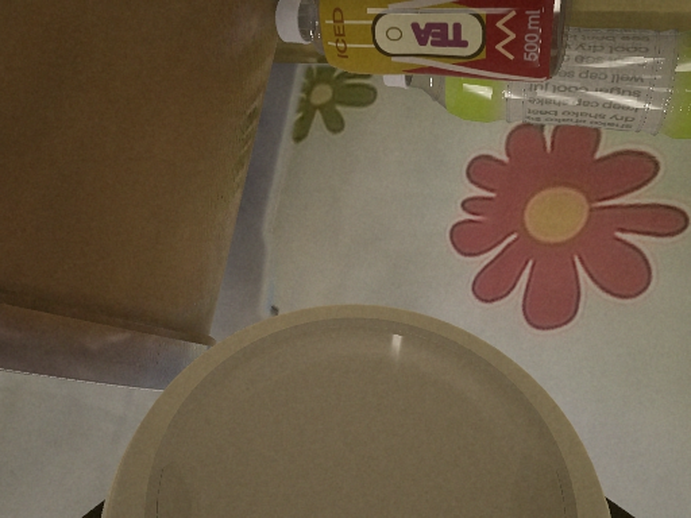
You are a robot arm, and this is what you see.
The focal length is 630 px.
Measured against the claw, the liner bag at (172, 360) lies left.
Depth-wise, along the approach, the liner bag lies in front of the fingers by nineteen centimetres.
